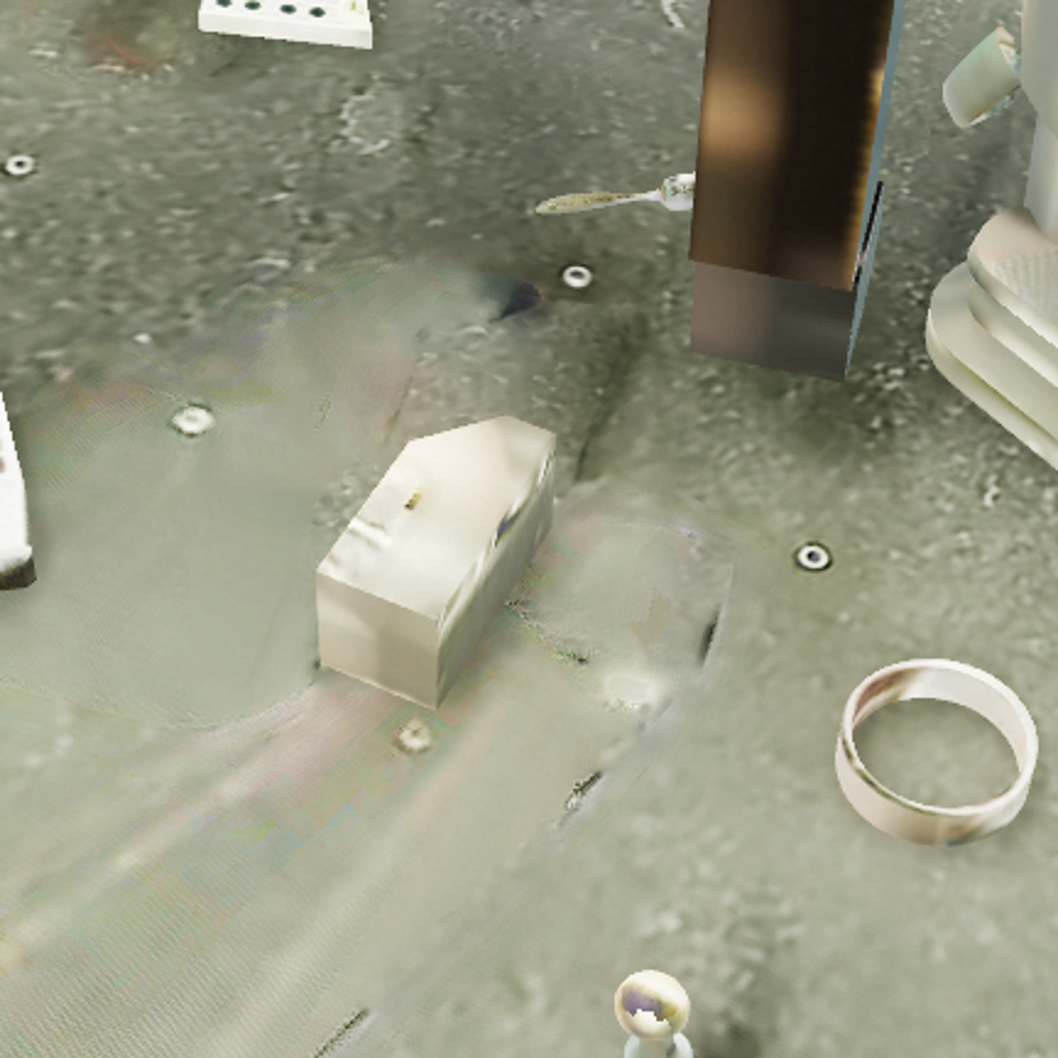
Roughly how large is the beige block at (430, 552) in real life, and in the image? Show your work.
Actual size ≈ 13.6 cm
Edges: (354, 675), (515, 418)
Size in the image = √((515 − 354)² + (675 − 418)²) = 303 px
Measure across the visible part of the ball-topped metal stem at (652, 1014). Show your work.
Actual size ≈ 2.5 cm
Edges: (617, 1018), (688, 1012)
Size in the image = √((688 − 617)² + (1018 − 1012)²) = 71 px
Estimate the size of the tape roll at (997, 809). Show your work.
Actual size ≈ 8.3 cm
Edges: (840, 737), (1032, 769)
Size in the image = √((1032 − 840)² + (769 − 737)²) = 195 px
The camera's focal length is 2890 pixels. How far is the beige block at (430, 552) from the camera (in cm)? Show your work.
Depth = focal length × actual size / size in the image = 2890 × 13.6 / 303 = 129.7 cm
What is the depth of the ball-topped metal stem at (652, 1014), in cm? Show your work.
Depth = focal length × actual size / size in the image = 2890 × 2.5 / 71 = 101.8 cm
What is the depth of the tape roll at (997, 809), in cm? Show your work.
Depth = focal length × actual size / size in the image = 2890 × 8.3 / 195 = 123.0 cm
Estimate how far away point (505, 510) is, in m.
1.269
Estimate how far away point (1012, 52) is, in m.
1.379
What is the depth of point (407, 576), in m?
1.242
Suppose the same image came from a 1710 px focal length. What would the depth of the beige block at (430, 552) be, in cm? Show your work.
Depth = focal length × actual size / size in the image = 1710 × 13.6 / 303 = 76.8 cm
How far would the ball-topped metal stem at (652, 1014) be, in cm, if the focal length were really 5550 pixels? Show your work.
Depth = focal length × actual size / size in the image = 5550 × 2.5 / 71 = 195.4 cm
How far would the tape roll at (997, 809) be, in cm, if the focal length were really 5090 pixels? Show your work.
Depth = focal length × actual size / size in the image = 5090 × 8.3 / 195 = 216.7 cm
